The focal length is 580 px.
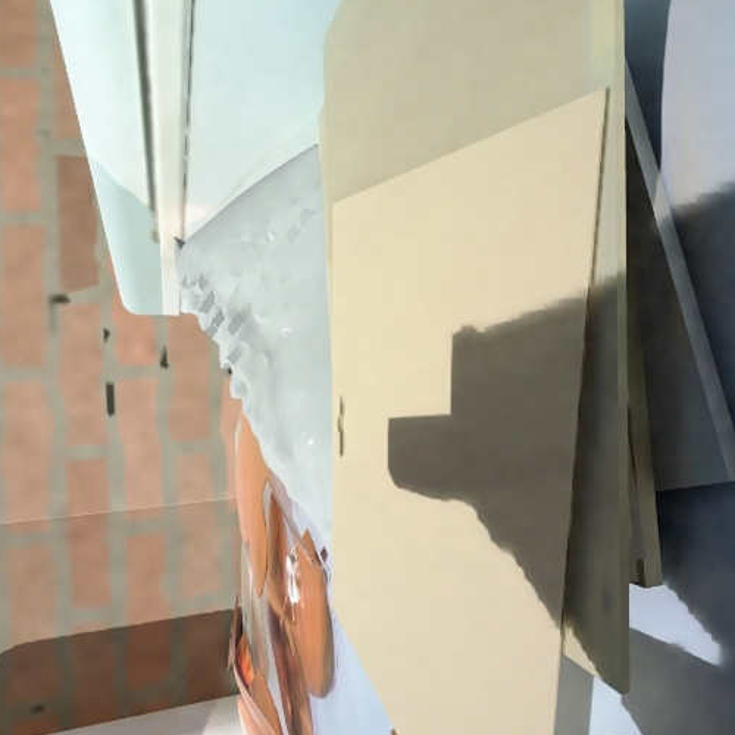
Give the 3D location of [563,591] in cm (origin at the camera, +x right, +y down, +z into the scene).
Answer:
(3.8, 4.4, 11.2)

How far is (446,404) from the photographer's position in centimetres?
15.7

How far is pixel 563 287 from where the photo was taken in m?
0.109

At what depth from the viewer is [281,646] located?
55.5cm

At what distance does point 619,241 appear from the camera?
10.0cm

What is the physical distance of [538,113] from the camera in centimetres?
11.8

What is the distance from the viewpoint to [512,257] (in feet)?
0.410

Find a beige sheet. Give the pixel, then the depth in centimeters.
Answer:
(410,497), 18.2 centimeters

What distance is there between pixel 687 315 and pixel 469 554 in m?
0.076

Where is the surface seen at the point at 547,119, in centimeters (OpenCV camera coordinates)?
(3.4, -4.7, 11.2)

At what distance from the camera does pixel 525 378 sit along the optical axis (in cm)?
12.2

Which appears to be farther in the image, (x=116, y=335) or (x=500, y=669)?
(x=116, y=335)

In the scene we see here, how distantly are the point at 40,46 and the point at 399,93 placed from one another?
1.041 metres

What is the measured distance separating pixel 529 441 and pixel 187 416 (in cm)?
87.9

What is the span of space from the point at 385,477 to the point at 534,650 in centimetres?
8.9

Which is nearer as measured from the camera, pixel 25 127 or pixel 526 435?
pixel 526 435

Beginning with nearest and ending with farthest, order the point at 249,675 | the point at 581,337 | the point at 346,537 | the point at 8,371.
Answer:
the point at 581,337, the point at 346,537, the point at 249,675, the point at 8,371

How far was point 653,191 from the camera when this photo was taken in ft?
0.390
